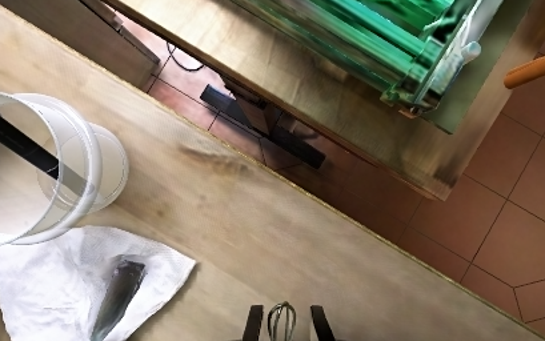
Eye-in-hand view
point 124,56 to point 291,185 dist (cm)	107
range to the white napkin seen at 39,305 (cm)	20
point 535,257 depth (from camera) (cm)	105
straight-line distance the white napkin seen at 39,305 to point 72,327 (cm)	3
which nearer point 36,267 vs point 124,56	point 36,267
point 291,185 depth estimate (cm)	19
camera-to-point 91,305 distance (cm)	19
